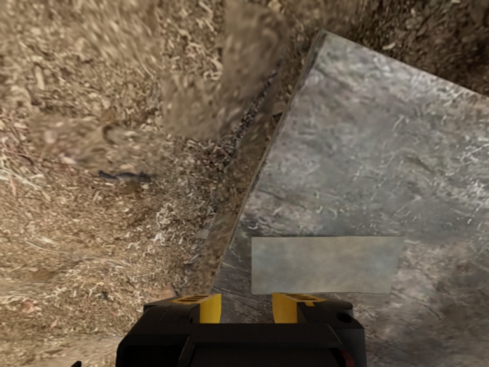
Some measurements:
- Estimate the left/right move needed to align the gripper with the surface at <450, 193>. (Unit: inches) Roughly is fine.
- Right 7 inches.
- Could you work out how far sideways the hand has to go to line up with the surface at <445, 320>? (Unit: inches) Roughly is fine.
- Right 9 inches.
- Estimate the camera's range to the surface at <445, 320>. (Unit: inches) Roughly is fine.
- About 8 inches.
